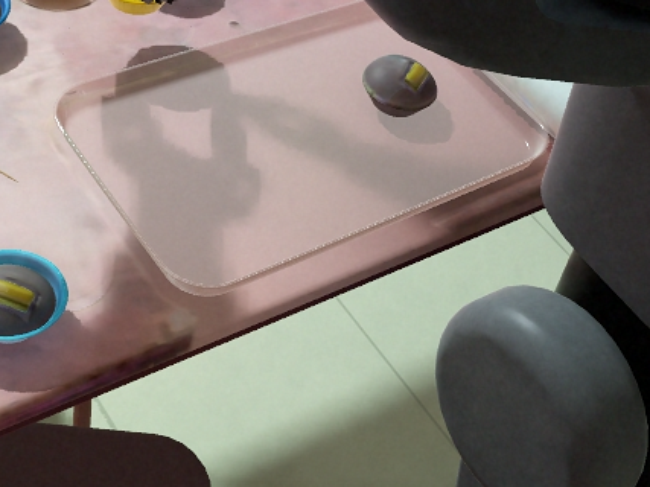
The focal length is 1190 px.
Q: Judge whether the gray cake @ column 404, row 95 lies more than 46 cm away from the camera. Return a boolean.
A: true
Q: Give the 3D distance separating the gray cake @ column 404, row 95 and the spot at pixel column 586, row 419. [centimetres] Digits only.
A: 39.8
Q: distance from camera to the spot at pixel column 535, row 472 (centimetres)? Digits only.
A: 67.6
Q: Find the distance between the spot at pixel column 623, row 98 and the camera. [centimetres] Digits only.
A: 58.7
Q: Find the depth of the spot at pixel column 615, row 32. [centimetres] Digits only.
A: 36.5
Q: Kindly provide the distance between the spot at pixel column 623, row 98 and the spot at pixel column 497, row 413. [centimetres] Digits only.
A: 20.3
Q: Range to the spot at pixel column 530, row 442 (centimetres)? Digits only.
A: 67.0
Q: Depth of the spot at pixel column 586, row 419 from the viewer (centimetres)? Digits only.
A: 63.6
